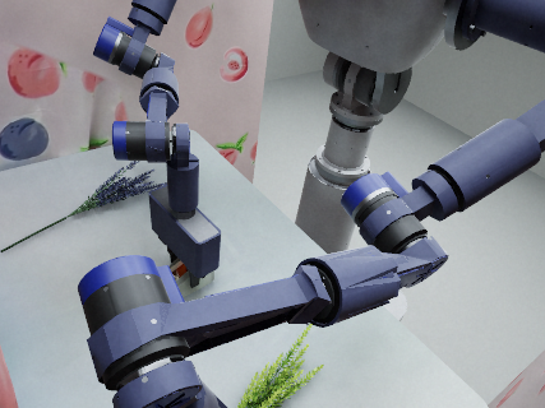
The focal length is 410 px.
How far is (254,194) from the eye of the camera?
1.03 m

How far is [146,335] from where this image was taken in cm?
25.2

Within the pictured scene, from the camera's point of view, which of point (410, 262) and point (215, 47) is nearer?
point (410, 262)

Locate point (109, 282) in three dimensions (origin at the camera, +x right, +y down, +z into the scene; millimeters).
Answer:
(-105, 51, 272)

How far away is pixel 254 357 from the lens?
0.70m

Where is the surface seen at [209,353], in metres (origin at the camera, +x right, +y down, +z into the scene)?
(-0.104, 0.251, 0.697)

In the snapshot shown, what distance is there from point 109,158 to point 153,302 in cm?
87.9

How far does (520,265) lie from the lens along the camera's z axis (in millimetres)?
2018

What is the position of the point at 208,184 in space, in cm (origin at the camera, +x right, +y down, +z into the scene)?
(-15.8, -4.9, 103.5)

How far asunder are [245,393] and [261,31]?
3.301ft

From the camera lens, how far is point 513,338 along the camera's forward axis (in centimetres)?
168.2

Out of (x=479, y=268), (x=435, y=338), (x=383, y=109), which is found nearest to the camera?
(x=383, y=109)

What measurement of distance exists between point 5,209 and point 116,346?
79.6cm

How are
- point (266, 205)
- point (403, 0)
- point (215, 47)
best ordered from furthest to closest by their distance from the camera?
1. point (215, 47)
2. point (266, 205)
3. point (403, 0)

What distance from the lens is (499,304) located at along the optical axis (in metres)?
1.81

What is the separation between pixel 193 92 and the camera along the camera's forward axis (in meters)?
1.21

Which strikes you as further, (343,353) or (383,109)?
(383,109)

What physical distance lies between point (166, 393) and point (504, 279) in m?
2.08

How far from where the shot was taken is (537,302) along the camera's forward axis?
184.6 centimetres

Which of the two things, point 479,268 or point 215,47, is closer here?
point 215,47

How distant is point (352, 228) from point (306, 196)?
160 millimetres

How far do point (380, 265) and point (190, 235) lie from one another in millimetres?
334

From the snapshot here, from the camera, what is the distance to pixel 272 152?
2515mm
